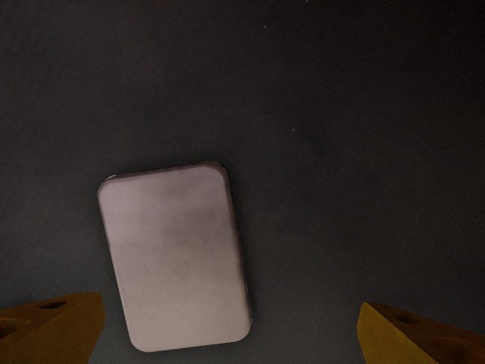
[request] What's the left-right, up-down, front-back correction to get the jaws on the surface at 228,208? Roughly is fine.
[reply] Move 0 centimeters left, 2 centimeters up and 4 centimeters forward.
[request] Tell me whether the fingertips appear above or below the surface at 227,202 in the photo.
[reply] In the photo, the fingertips are below the surface at 227,202.
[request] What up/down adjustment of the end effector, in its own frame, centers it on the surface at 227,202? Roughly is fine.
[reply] 2 centimeters up in the wrist view.
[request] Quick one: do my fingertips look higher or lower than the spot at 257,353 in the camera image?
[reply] In the camera image, the fingertips appear higher than the spot at 257,353.
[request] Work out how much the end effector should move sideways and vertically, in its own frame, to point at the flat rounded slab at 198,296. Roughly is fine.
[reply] Aligning the claw with the flat rounded slab at 198,296 in the tool frame takes 2 centimeters left and 2 centimeters down.
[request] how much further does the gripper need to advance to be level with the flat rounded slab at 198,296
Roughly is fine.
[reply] That'd be 3 centimeters.
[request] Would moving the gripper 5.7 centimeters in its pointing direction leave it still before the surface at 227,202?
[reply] No
